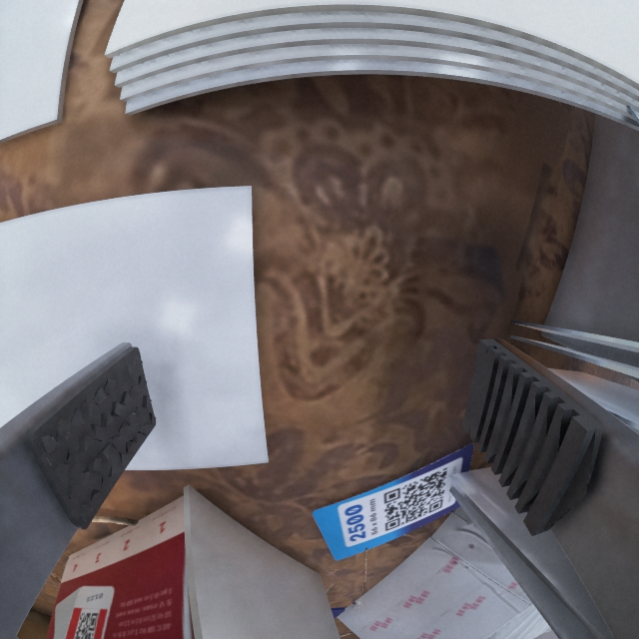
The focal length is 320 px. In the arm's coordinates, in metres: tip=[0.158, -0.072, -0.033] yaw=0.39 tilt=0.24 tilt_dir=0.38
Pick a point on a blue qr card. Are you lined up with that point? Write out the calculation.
Blue qr card: at (348, 532)
Going straight down, the gripper lands at: (287, 340)
Error right in the image: about 0.025 m
Error up in the image: about -0.108 m
Image right, in the arm's axes = (cos(yaw), sin(yaw)) = (cos(0.39), sin(0.39)) = (0.925, 0.380)
Image up, in the arm's axes = (-sin(yaw), cos(yaw)) = (-0.380, 0.925)
Move = error right * image right + error up * image up = 0.025 * (0.925, 0.380) + (-0.108) * (-0.380, 0.925) = (0.064, -0.090) m
New position = tip + move = (0.158, -0.072) + (0.064, -0.090) = (0.222, -0.162) m
Distance to move = sqrt(0.064^2 + (-0.090)^2) = 0.110 m
Lined up (within 0.02 m)? 0.110 >= 0.02, so no
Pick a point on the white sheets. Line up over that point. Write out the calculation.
White sheets: at (144, 95)
Going straight down, the gripper lands at: (287, 340)
Error right in the image: about -0.040 m
Error up in the image: about 0.077 m
Image right, in the arm's axes = (cos(yaw), sin(yaw)) = (cos(0.39), sin(0.39)) = (0.925, 0.380)
Image up, in the arm's axes = (-sin(yaw), cos(yaw)) = (-0.380, 0.925)
Move = error right * image right + error up * image up = -0.040 * (0.925, 0.380) + 0.077 * (-0.380, 0.925) = (-0.066, 0.056) m
New position = tip + move = (0.158, -0.072) + (-0.066, 0.056) = (0.092, -0.016) m
Distance to move = sqrt((-0.066)^2 + 0.056^2) = 0.087 m
Lined up already (within 0.02 m)? 0.087 >= 0.02, so no
